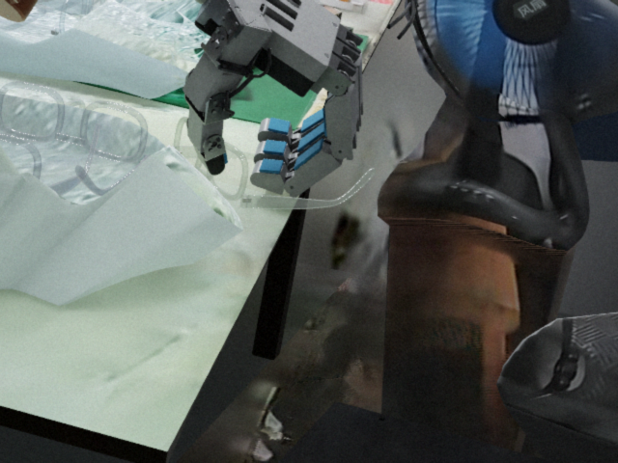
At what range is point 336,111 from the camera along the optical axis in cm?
188.8

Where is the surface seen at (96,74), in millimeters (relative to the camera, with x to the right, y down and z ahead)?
(-210, -155, 2181)

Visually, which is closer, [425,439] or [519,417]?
[425,439]

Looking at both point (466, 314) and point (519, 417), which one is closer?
point (519, 417)

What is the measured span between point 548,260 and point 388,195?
24.8 cm

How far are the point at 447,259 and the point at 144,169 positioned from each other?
1.538 metres

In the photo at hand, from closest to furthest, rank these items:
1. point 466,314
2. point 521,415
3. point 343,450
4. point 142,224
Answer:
1. point 142,224
2. point 343,450
3. point 521,415
4. point 466,314

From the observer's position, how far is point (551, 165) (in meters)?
3.209

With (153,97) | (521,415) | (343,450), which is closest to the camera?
(153,97)

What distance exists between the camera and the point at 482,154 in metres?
3.244

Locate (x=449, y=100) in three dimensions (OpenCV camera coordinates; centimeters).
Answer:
(20.6, -19.2, 324.3)

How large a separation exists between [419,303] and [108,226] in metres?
1.628

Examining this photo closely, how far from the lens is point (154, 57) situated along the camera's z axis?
219.0 centimetres

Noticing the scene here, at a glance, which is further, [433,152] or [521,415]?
[433,152]

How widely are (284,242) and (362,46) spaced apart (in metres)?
1.040

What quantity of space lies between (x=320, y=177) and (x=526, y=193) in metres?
1.356

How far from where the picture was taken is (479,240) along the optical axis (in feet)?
10.314

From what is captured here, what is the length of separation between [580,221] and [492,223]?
0.601ft

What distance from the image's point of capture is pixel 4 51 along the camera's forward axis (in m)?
2.186

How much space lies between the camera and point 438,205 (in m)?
3.105

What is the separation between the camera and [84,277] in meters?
1.610

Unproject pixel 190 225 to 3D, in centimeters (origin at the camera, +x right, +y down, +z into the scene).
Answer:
(-8.8, -0.5, 165.0)

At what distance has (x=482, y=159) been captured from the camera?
10.654 feet
